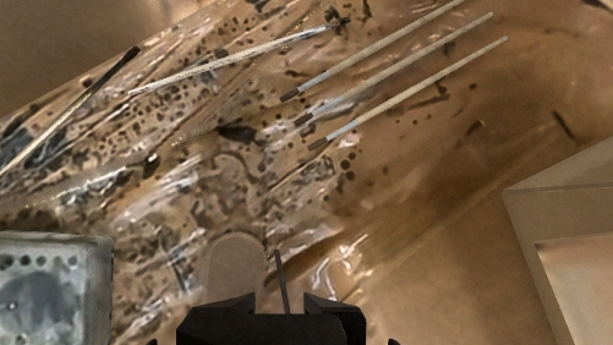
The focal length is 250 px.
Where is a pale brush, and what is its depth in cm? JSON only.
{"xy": [357, 121], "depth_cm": 19.1}
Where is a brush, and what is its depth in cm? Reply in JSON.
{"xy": [387, 39], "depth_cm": 19.4}
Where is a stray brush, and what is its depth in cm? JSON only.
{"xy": [47, 133], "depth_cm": 19.3}
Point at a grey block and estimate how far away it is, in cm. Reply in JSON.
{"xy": [32, 277], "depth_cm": 16.4}
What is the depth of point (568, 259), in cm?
10.3
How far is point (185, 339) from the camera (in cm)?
10.3
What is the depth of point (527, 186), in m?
0.174
